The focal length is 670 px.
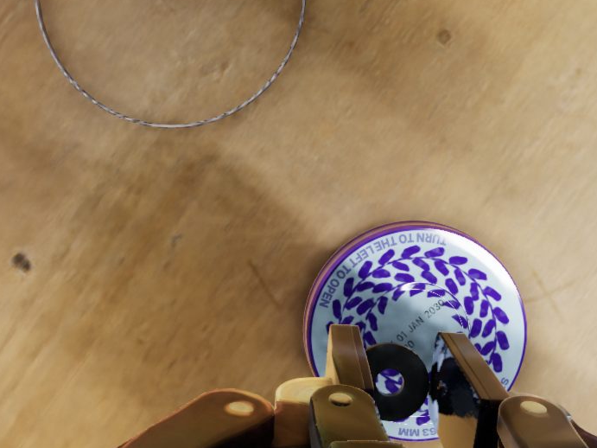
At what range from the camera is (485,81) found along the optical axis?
0.20m

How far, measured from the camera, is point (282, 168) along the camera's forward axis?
20.2 cm

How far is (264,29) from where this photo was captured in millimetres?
199

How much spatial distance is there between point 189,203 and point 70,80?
0.163 feet

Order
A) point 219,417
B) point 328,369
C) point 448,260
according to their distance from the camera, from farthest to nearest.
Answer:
point 448,260 → point 328,369 → point 219,417

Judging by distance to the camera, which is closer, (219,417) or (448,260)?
(219,417)

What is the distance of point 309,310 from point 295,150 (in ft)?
0.16

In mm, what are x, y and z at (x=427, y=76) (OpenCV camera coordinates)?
(38, -44, 201)

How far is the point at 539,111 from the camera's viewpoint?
7.95 inches

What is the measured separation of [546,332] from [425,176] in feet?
0.20

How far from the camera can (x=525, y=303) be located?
0.21 m

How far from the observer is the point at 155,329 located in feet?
0.68

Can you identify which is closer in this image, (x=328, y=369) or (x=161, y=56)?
(x=328, y=369)

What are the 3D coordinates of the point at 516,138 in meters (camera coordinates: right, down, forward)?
(0.065, -0.025, 0.203)

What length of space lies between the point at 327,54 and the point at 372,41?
14 millimetres

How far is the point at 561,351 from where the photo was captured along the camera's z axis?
0.684 feet

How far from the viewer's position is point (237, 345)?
0.21 metres
